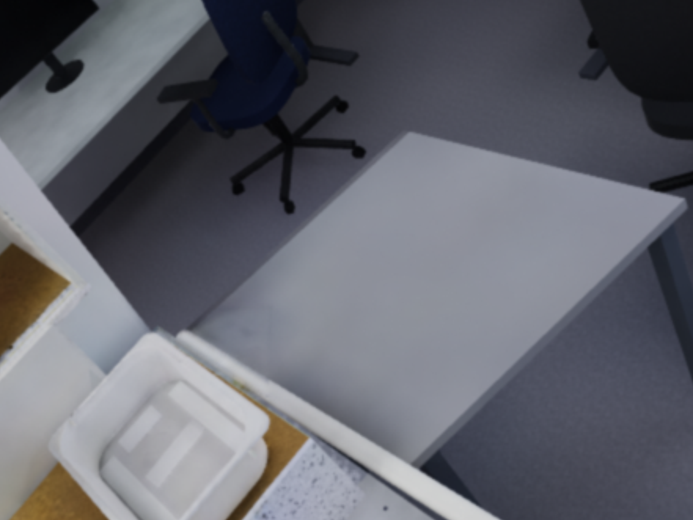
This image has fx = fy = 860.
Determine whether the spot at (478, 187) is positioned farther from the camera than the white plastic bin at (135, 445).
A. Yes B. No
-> A
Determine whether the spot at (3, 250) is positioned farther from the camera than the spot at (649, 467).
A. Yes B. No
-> B
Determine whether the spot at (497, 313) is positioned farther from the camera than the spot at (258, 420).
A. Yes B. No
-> A
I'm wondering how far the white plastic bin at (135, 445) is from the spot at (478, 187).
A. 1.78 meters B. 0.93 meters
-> B
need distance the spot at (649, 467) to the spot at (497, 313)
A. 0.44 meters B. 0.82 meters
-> B
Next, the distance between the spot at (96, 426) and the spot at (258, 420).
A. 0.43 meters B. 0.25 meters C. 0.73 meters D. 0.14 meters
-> A
